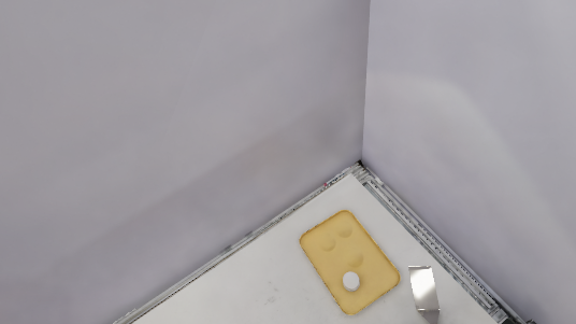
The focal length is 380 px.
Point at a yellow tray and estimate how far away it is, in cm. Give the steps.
Position in the image: (337, 237)
Opposite edges: (323, 220), (376, 300)
Apparent span = sqrt((376 - 323)**2 + (300 - 220)**2) = 96 px
True span ~ 31.3 cm
Distance = focal length * true span / apparent span = 380 * 31.3 / 96 = 123.9 cm
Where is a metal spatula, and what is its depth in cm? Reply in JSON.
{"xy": [426, 296], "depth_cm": 118.3}
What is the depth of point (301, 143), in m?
1.215
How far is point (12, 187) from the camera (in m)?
0.736
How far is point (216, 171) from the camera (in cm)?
106.1
